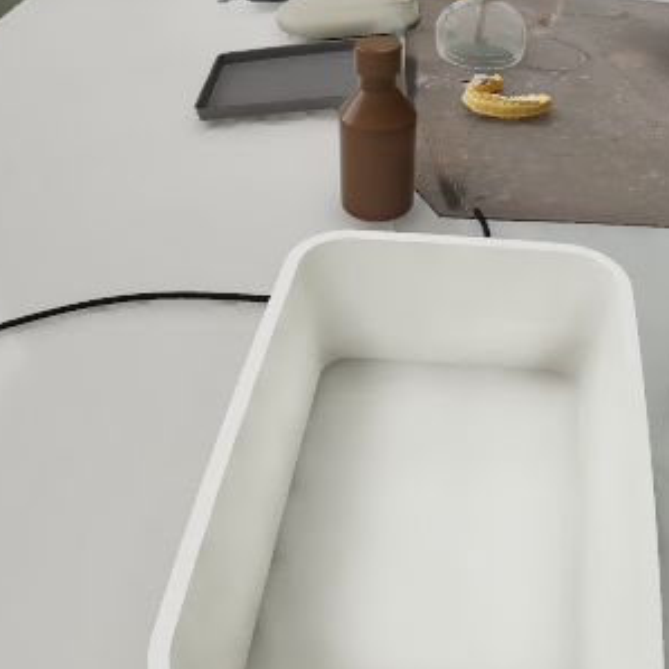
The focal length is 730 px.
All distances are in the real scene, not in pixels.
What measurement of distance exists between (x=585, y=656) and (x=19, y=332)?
11.07 inches

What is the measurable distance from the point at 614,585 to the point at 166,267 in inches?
10.34

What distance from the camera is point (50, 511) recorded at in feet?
0.844

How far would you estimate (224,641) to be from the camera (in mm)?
190

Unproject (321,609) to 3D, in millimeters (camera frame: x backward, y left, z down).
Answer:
(-222, 6, 87)

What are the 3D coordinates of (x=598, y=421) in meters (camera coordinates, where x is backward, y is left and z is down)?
(-0.237, -0.089, 0.030)

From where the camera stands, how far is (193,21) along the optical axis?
2.133 feet

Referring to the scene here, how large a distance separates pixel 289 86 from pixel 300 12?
129mm

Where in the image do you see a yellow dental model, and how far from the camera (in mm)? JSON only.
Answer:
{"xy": [479, 81], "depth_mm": 471}

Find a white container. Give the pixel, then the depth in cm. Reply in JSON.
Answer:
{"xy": [435, 562], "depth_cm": 23.3}

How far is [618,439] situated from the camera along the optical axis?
206mm

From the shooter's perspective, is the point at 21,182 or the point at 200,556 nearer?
the point at 200,556

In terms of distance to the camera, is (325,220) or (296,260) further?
(325,220)

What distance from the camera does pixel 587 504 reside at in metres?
0.230

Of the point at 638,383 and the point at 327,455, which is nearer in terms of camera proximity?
the point at 638,383

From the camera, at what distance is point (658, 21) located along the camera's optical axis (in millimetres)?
645

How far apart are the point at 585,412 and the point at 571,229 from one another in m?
0.146

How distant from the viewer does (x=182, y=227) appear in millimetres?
388

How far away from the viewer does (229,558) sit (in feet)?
0.640
